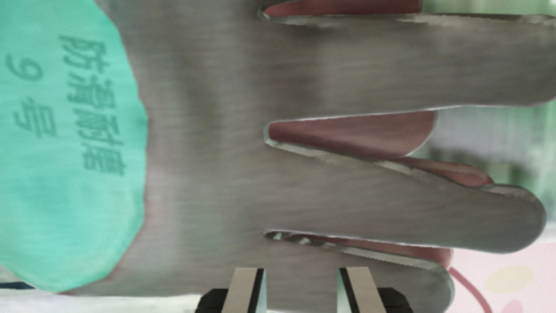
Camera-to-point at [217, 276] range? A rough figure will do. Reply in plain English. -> From where the picture was taken, the point at [217, 276] is about 0.20m away.
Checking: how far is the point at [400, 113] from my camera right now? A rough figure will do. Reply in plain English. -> The point at [400, 113] is at a depth of 0.18m.
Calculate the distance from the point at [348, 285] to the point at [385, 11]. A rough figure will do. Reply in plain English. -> Between the point at [348, 285] and the point at [385, 11], the distance is 0.07m.
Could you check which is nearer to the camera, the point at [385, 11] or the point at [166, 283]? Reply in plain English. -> Comparing how far the point at [385, 11] and the point at [166, 283] are from the camera, the nearer is the point at [385, 11].
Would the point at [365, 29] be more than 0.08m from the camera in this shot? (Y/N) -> Y
